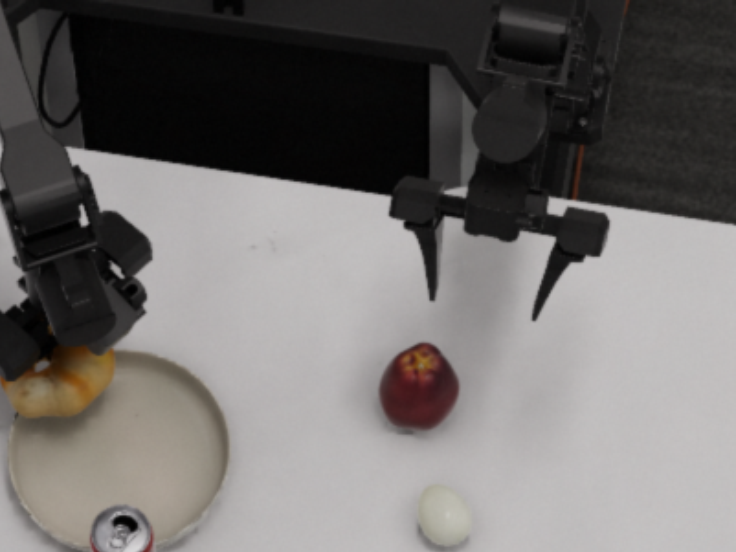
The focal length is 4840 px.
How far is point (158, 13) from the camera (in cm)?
468.4
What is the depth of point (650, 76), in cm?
548.3
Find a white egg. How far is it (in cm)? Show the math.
Pixel: (441, 521)
Edge pixels: (444, 484), (444, 544)
Size in the image = 544 − 484 = 60 px
Real size ≈ 5.6 cm
Depth = focal length × real size ÷ size in the image = 4840 × 5.6 ÷ 60 = 451.7 cm
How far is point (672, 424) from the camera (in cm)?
448.2
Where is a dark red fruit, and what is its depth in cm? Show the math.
Pixel: (426, 389)
Edge pixels: (389, 361), (445, 417)
Size in the image = √((445 − 389)² + (417 − 361)²) = 79 px
Real size ≈ 7.5 cm
Depth = focal length × real size ÷ size in the image = 4840 × 7.5 ÷ 79 = 459.5 cm
